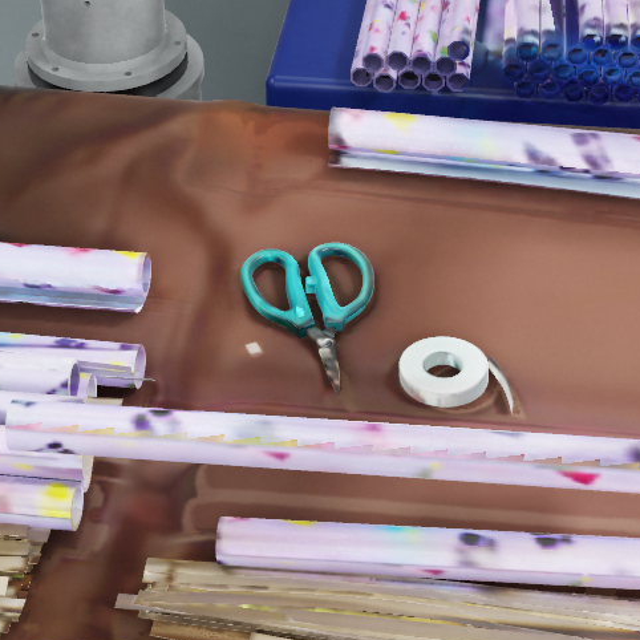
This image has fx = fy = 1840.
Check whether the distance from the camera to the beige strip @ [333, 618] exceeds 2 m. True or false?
False.
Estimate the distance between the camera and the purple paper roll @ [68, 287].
Approx. 1.21 m.
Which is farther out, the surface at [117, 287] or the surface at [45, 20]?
The surface at [45, 20].
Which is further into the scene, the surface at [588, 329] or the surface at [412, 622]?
The surface at [588, 329].
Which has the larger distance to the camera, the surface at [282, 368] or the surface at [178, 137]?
The surface at [178, 137].
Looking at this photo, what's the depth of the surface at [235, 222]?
Approx. 1.30 m.
